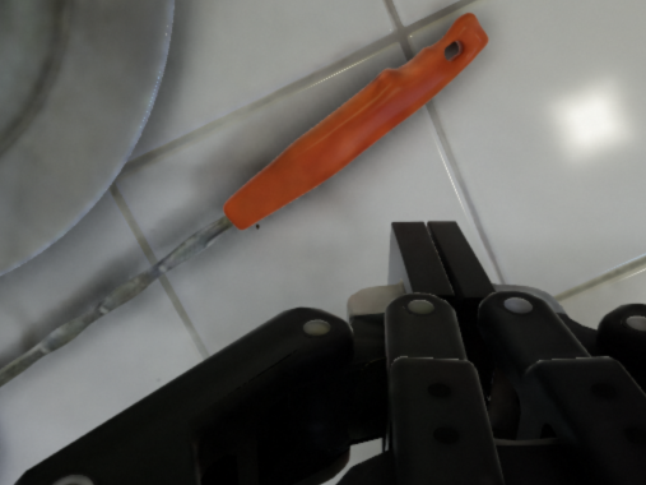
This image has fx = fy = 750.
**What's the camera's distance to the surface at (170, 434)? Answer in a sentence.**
From the lens, the surface at (170, 434) is about 9.5 cm away.

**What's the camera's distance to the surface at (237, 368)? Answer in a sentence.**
From the lens, the surface at (237, 368) is about 11.0 cm away.

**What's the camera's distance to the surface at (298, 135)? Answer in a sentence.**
From the lens, the surface at (298, 135) is about 25.7 cm away.

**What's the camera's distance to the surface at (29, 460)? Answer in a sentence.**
From the lens, the surface at (29, 460) is about 28.5 cm away.

